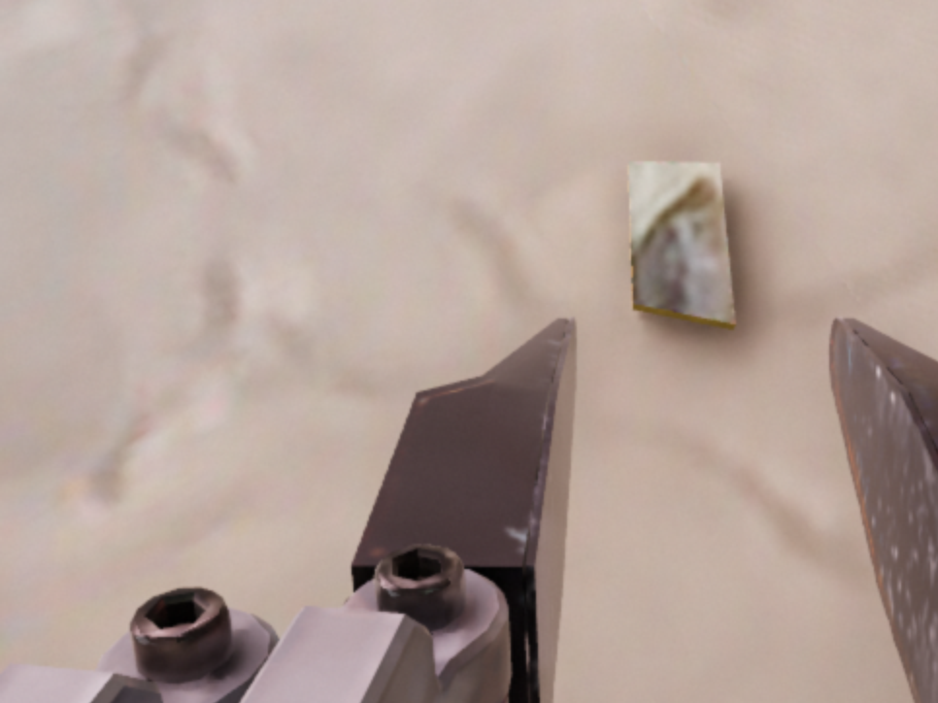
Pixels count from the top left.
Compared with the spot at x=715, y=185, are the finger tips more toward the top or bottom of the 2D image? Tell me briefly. The finger tips are nearer the bottom of the 2D image than the spot at x=715, y=185.
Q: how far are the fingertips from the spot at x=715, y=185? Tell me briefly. About 41 mm straight-line.
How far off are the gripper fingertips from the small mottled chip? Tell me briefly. About 35 mm.
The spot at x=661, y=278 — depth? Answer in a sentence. I'd say 166 mm.
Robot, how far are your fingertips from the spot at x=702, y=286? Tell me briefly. Close to 32 mm.
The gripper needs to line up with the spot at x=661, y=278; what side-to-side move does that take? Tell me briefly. 4 mm to the left, approximately.
